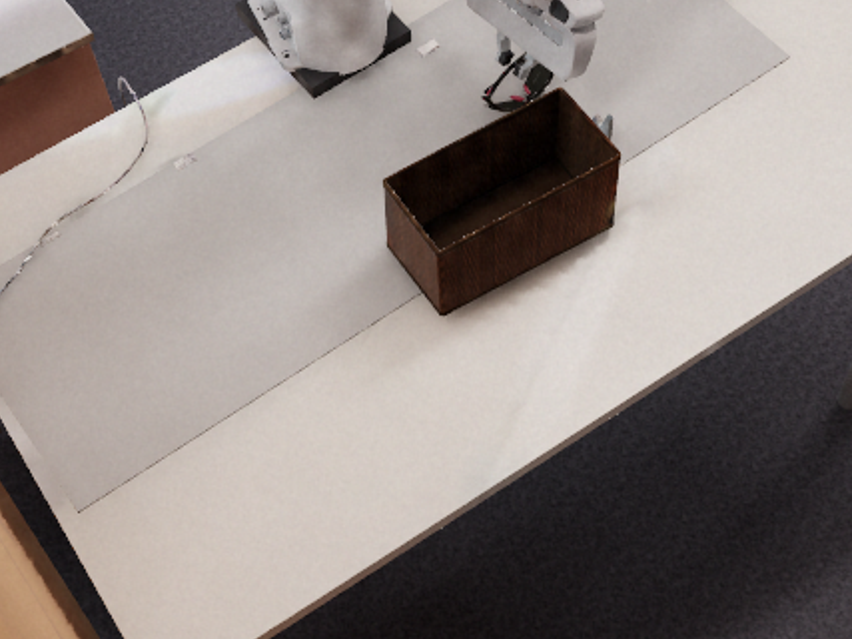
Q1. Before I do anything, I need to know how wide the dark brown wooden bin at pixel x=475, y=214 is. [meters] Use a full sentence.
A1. To fit around the dark brown wooden bin at pixel x=475, y=214, the fingers should spread 0.19 m.

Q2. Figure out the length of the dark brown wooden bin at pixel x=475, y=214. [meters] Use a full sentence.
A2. End to end, the dark brown wooden bin at pixel x=475, y=214 spans about 0.31 m.

